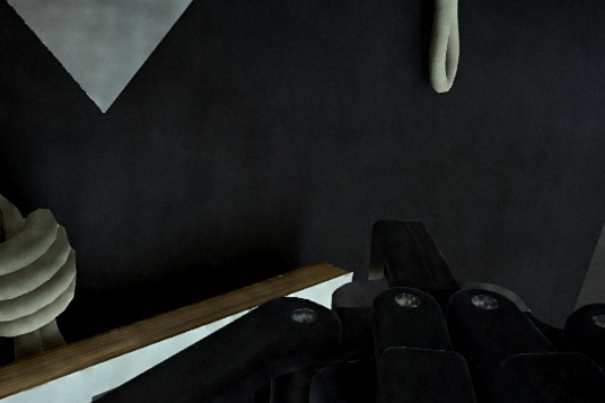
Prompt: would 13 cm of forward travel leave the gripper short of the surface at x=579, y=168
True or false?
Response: true

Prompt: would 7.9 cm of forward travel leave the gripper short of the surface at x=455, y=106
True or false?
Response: true

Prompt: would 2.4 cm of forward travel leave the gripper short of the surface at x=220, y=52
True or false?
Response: false

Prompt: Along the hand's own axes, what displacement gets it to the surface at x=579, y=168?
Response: right 13.5 cm / down 4.4 cm / forward 20.5 cm

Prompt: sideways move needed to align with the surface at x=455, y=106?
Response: right 3.9 cm

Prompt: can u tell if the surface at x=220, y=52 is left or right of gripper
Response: left

